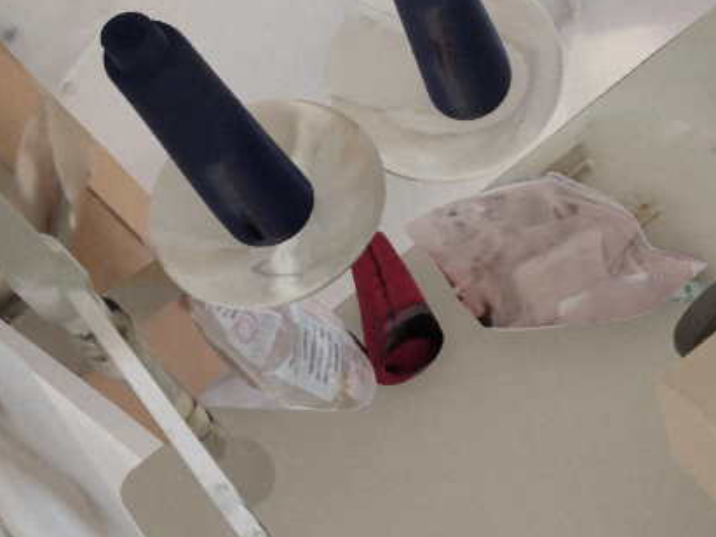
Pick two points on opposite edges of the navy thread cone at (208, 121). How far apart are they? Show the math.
Real size ≈ 4.2 cm
Edge pixels: (169, 156), (236, 98)
Size in the image = sqrt((236 - 169)^2 + (156 - 98)^2) = 89 px
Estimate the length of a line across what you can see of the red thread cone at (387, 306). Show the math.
Real size ≈ 4.3 cm
Edge pixels: (360, 315), (423, 296)
Size in the image = sqrt((423 - 360)^2 + (315 - 296)^2) = 66 px
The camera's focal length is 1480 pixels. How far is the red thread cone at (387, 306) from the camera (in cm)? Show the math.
Depth = focal length * real size / size in the image = 1480 * 4.3 / 66 = 96.4 cm
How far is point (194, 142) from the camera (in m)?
0.65
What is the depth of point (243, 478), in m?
0.92
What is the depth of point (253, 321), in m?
0.84
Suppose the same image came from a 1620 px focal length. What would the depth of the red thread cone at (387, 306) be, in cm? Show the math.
Depth = focal length * real size / size in the image = 1620 * 4.3 / 66 = 105.5 cm
